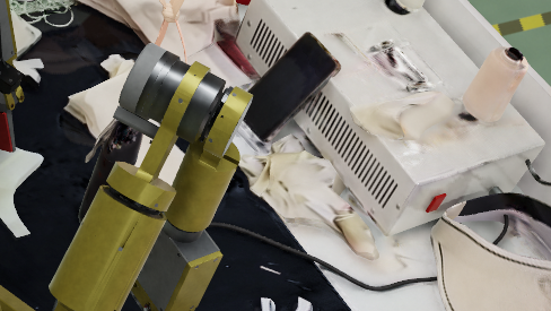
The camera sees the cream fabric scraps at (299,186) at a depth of 1.6 m.
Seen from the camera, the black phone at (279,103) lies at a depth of 1.7 m.
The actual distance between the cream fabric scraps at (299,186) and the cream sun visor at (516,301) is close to 0.3 m.
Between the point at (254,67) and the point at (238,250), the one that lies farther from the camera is the point at (254,67).
